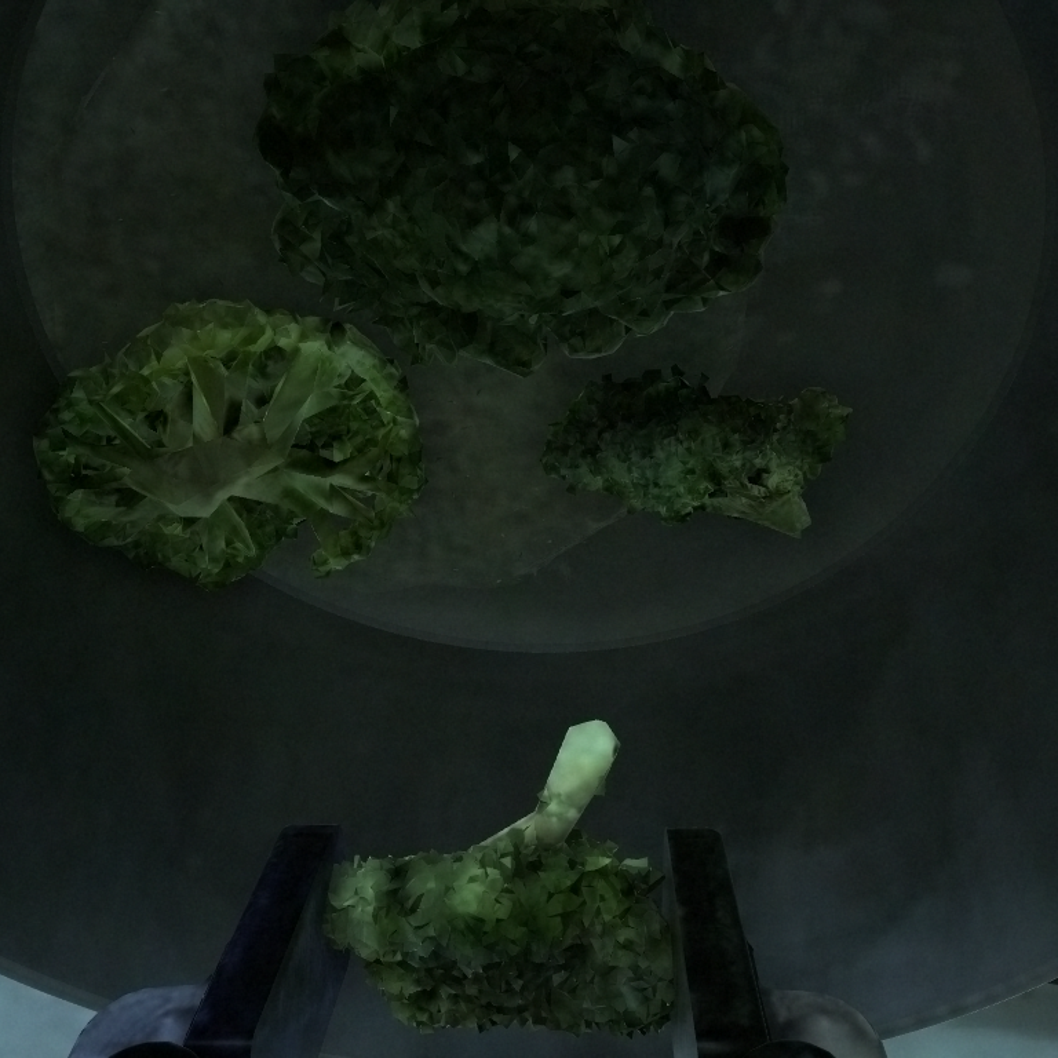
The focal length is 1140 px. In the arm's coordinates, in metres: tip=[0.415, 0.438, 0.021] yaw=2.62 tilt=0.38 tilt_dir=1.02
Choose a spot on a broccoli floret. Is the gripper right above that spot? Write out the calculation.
Broccoli floret: at (653, 424)
Spot straight below the gripper: (530, 427)
Error right in the image ≈ 0.022 m
Error up in the image ≈ 0.014 m
Image right, in the arm's axes = (cos(yaw), sin(yaw)) = (cos(2.62), sin(2.62)) = (-0.867, 0.498)
Image up, in the arm's axes = (-sin(yaw), cos(yaw)) = (-0.498, -0.867)
Move = error right · image right + error up · image up = 0.022 · (-0.867, 0.498) + 0.014 · (-0.498, -0.867) = (-0.026, -0.001) m
New position = tip + move = (0.415, 0.438) + (-0.026, -0.001) = (0.389, 0.437) m
Length of the move = √((-0.026)² + (-0.001)²) = 0.026 m
Lined up (within 0.02 m)? 0.026 ≥ 0.02, so no
